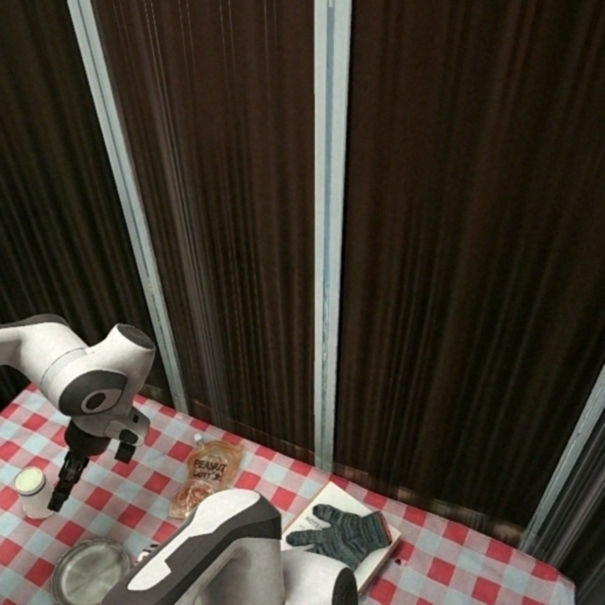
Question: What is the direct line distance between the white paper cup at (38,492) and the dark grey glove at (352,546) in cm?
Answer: 58

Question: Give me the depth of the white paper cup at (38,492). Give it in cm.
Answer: 124

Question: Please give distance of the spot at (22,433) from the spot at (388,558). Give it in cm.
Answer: 80

